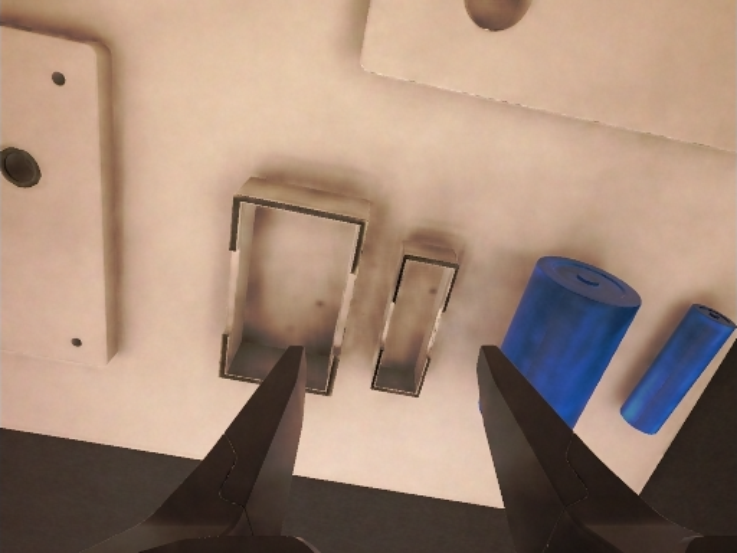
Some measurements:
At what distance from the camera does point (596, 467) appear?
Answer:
96 millimeters
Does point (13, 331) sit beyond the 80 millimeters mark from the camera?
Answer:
yes
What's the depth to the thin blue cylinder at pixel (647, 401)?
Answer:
180 millimeters
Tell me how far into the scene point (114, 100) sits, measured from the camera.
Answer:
149 millimeters
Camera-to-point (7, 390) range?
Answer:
198 millimeters
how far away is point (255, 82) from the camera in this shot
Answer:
146 millimeters
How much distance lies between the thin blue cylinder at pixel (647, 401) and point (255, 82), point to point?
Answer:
173 millimeters
